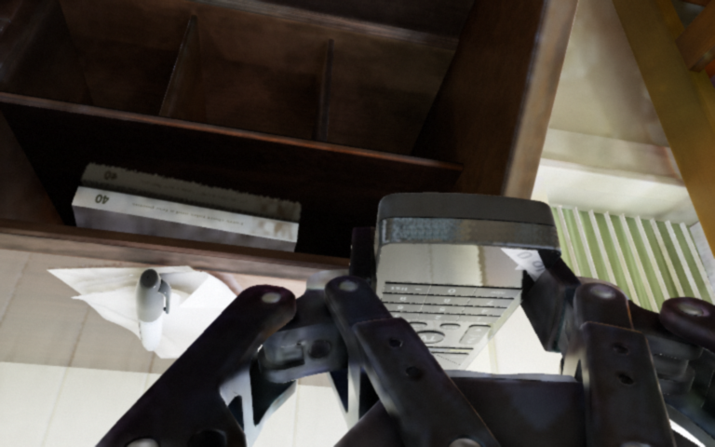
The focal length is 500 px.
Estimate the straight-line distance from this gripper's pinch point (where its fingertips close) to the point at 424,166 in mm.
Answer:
244

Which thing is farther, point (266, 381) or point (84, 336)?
point (84, 336)

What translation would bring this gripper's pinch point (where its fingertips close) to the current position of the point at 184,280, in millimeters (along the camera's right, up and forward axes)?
(-142, -27, 155)

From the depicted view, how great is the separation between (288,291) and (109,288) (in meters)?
0.267

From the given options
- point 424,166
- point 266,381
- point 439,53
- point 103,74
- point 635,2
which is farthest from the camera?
point 635,2

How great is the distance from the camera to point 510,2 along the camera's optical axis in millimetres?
360

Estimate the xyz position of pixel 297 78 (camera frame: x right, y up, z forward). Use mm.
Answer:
(-60, 146, 505)

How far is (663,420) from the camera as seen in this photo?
0.079m

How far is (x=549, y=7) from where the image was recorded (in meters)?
0.303

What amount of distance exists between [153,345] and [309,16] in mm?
308

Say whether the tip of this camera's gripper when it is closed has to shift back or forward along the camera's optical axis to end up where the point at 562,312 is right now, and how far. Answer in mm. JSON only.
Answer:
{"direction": "back", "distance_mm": 38}

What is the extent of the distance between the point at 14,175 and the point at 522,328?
0.574 meters

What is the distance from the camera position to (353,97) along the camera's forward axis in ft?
1.719

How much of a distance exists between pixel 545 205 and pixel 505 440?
0.075m

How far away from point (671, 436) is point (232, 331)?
80 millimetres

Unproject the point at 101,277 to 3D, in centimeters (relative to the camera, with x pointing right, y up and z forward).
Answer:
(-16.8, -3.6, 32.9)

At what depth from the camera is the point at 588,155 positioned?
0.840 metres

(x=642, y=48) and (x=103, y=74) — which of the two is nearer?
(x=103, y=74)

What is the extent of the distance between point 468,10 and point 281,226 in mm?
258

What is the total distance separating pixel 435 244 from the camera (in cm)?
13.0

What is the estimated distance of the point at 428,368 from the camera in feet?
0.293

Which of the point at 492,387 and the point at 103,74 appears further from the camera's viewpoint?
the point at 103,74

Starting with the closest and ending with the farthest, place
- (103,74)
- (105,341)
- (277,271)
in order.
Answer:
(277,271) → (105,341) → (103,74)

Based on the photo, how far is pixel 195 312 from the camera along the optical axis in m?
0.372

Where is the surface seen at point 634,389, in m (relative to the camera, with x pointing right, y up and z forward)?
(0.047, -0.028, 0.086)

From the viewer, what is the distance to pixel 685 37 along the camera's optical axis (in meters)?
0.824

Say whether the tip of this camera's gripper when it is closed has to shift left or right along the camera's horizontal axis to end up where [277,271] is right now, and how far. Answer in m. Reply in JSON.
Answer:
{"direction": "left", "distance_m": 0.080}
